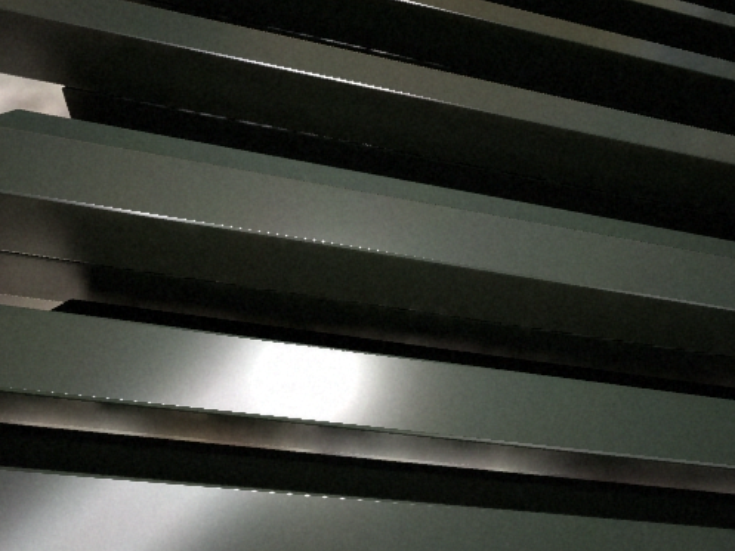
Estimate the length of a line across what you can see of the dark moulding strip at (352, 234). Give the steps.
Physical size ≈ 1.2 cm
Opposite edges: (343, 299), (359, 190)
Size in the image = √((359 − 343)² + (299 − 190)²) = 110 px
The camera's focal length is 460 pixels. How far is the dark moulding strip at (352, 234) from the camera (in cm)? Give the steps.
Distance from the camera = focal length × physical size / size in the image = 460 × 1.2 / 110 = 5.0 cm
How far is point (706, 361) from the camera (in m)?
0.061
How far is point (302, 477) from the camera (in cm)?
4.6
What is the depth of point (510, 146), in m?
0.069
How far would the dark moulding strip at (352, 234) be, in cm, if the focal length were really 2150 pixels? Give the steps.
Distance from the camera = focal length × physical size / size in the image = 2150 × 1.2 / 110 = 23.5 cm
